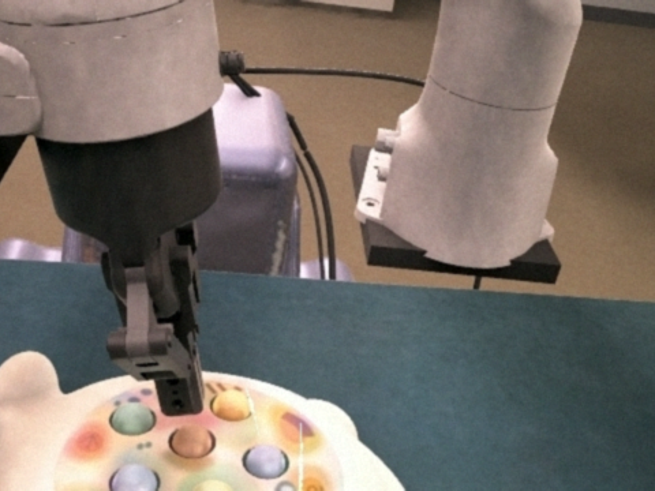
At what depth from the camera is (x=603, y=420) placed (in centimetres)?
60.0

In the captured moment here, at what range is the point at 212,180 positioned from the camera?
0.367 metres

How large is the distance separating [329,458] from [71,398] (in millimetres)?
146

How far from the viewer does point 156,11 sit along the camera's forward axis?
30.6 centimetres

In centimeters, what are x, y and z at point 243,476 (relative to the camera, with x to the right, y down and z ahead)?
(-4.3, 11.9, 43.8)

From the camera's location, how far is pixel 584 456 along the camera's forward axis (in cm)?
56.5

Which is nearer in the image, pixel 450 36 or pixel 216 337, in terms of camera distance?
pixel 216 337

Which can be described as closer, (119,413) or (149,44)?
(149,44)

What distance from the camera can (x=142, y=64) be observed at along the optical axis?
0.311 m

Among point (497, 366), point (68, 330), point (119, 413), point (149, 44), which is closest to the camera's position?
point (149, 44)

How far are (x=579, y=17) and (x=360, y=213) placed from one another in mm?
246

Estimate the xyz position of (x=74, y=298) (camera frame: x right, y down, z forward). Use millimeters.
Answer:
(-186, 39, 626)

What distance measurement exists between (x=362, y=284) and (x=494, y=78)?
19.5 centimetres

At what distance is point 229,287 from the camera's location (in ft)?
2.195

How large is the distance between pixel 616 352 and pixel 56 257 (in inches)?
34.98

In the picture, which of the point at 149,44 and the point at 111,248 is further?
the point at 111,248

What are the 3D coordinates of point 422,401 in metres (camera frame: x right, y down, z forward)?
(0.066, 0.108, 0.587)

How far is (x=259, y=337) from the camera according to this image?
62.0 cm

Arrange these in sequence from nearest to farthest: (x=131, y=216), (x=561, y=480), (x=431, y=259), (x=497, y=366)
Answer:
(x=131, y=216), (x=561, y=480), (x=497, y=366), (x=431, y=259)

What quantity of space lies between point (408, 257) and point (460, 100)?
14.1cm

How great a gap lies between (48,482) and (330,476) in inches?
5.58

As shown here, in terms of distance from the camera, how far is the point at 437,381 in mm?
609

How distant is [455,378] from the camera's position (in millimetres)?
615
